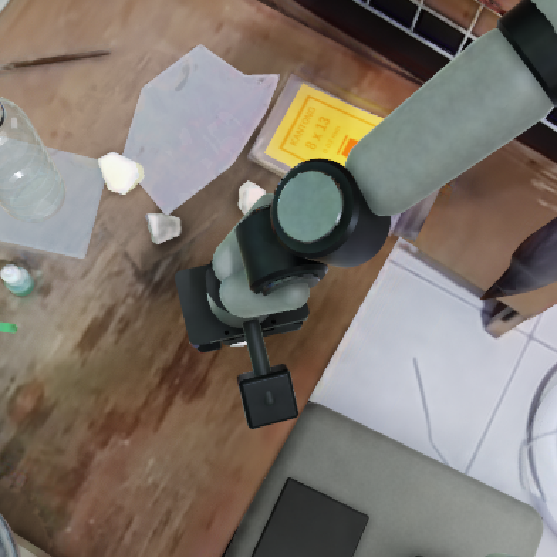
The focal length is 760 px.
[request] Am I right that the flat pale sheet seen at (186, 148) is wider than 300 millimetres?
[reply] no
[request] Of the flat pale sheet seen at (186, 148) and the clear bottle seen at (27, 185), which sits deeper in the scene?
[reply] flat pale sheet
